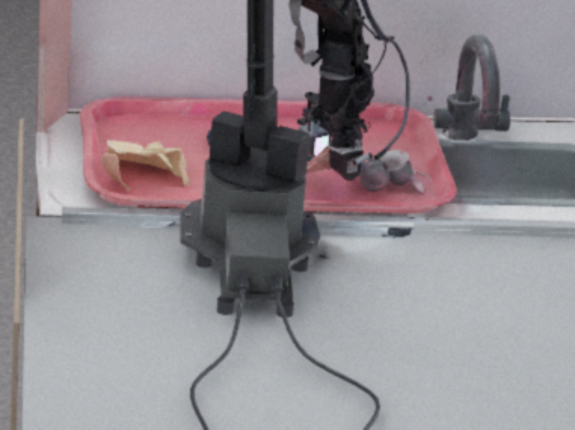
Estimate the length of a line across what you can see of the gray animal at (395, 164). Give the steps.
Actual span ≈ 3.9 cm
Edges: (394, 184), (396, 149)
Apparent span = √((396 − 394)² + (184 − 149)²) = 35 px
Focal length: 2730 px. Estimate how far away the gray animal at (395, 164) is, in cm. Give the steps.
Distance from the camera = focal length × actual span ÷ apparent span = 2730 × 3.9 ÷ 35 = 304.2 cm
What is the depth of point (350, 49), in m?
2.958
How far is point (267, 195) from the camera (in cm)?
280.2
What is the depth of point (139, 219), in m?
2.937
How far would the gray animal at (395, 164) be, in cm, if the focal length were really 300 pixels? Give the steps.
Distance from the camera = focal length × actual span ÷ apparent span = 300 × 3.9 ÷ 35 = 33.4 cm
